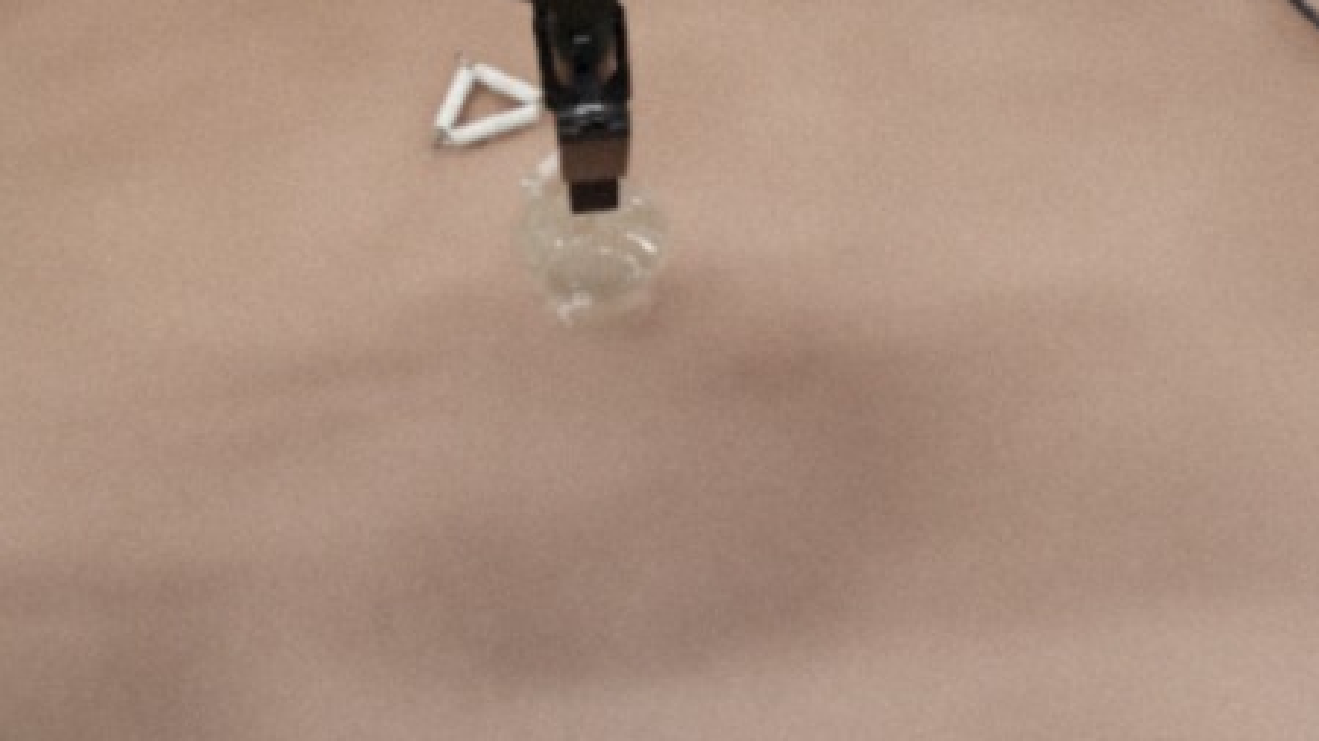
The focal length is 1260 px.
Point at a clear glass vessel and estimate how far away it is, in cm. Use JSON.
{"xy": [616, 253], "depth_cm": 57.7}
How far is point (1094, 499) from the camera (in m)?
0.561
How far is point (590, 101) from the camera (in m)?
0.465
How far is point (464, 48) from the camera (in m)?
0.823
